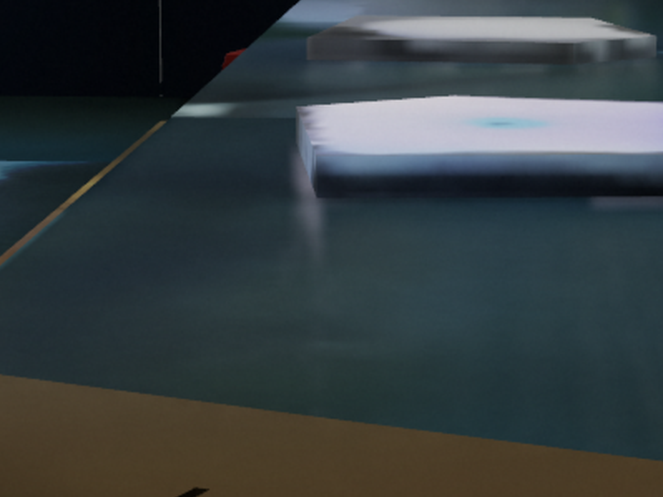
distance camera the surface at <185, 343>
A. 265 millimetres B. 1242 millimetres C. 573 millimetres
C. 573 millimetres
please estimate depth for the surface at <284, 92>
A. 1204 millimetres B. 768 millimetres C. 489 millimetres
A. 1204 millimetres
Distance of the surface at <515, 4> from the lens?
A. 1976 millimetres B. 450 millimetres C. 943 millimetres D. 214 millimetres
A. 1976 millimetres
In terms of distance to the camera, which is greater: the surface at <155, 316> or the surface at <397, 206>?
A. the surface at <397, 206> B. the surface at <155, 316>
A. the surface at <397, 206>
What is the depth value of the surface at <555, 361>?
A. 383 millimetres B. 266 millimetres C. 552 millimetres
C. 552 millimetres
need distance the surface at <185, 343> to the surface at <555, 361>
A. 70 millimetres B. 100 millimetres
B. 100 millimetres
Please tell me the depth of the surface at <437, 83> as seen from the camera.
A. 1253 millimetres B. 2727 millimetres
A. 1253 millimetres
